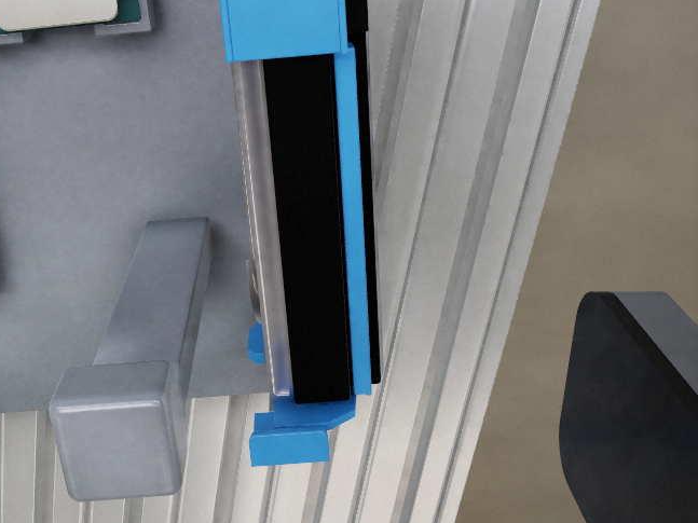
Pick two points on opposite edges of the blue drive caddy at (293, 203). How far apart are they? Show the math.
Physical size: about 2.5 cm
Opposite edges: (246, 206), (373, 200)
Size in the image = sqrt((373 - 246)^2 + (206 - 200)^2) = 127 px
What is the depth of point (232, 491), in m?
0.395
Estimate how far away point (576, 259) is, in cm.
123.6
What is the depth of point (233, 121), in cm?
30.7
